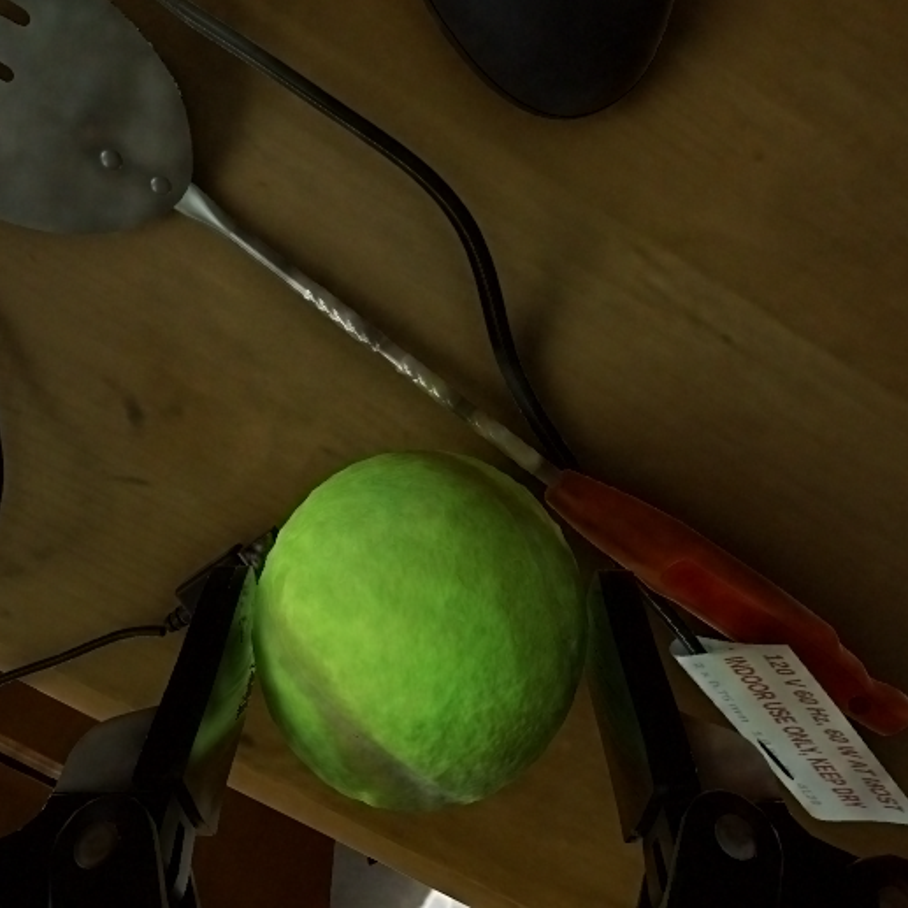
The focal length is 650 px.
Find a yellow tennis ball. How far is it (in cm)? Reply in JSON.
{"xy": [478, 654], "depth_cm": 9.4}
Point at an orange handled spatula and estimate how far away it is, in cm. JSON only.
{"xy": [72, 81], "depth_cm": 13.6}
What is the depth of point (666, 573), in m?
0.15
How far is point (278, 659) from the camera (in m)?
0.10
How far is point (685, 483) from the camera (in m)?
0.17
